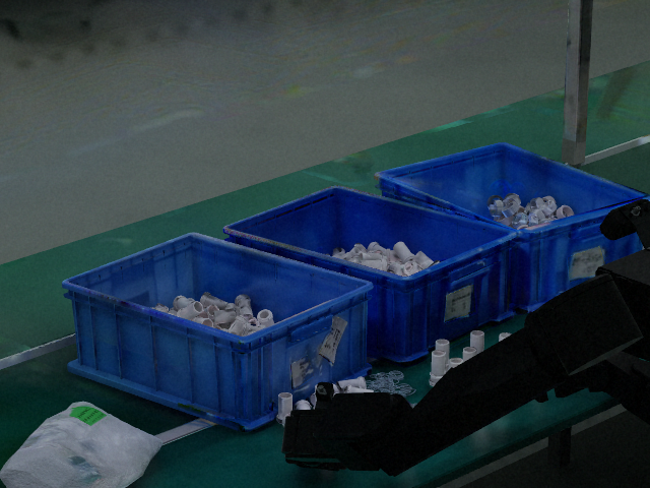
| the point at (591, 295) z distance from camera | 3.35 m. |
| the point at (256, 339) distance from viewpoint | 4.06 m. |
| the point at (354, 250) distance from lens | 4.75 m. |
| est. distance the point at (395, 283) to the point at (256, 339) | 0.37 m. |
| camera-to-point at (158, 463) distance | 4.00 m. |
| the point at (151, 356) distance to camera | 4.23 m. |
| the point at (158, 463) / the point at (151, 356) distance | 0.29 m. |
